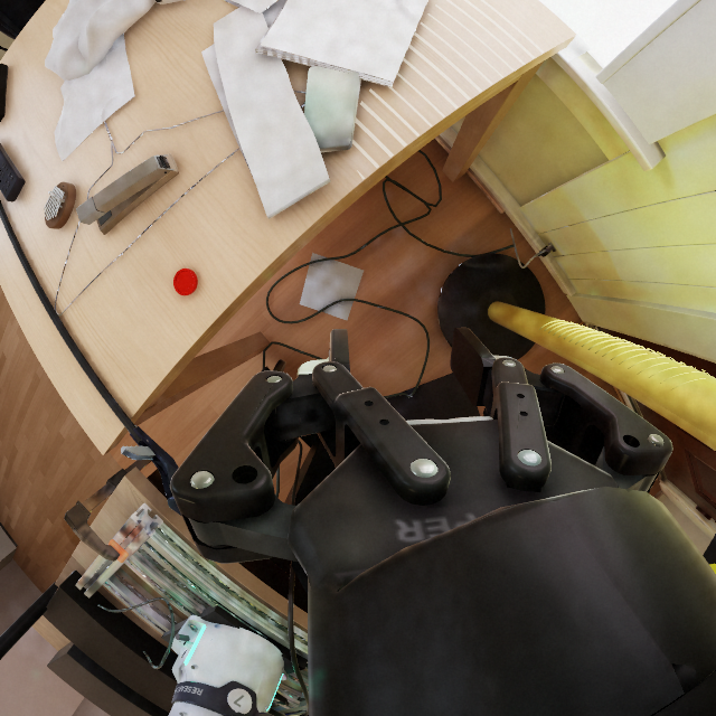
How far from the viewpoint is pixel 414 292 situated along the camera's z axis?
109.6cm

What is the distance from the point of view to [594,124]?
0.392 m

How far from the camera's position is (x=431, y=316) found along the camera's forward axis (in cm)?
110.6

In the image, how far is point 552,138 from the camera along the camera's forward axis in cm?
56.1

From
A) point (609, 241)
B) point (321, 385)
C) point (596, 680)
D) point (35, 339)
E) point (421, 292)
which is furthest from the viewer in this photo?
point (421, 292)

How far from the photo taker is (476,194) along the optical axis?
3.320 feet

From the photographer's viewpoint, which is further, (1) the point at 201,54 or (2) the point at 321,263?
(2) the point at 321,263

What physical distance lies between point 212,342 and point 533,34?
1210 mm

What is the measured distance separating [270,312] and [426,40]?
937 millimetres

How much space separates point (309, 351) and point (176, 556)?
82.5 cm

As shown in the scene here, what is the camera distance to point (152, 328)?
1.324 feet

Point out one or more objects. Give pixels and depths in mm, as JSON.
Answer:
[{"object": "yellow barrier post", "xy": [506, 289], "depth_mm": 1001}, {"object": "long paper strip", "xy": [258, 83], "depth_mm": 312}, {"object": "grey stapler", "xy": [156, 177], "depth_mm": 344}, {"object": "folded white napkins", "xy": [341, 40], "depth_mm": 299}]

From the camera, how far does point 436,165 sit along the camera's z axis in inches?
39.55

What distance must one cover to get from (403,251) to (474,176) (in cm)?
33.1

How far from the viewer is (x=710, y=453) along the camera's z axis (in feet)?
2.164

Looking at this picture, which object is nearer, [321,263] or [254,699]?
[254,699]

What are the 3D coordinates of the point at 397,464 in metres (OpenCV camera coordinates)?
(0.008, 0.022, 0.074)

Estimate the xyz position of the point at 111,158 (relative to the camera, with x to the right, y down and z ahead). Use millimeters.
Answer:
(-333, -269, 362)
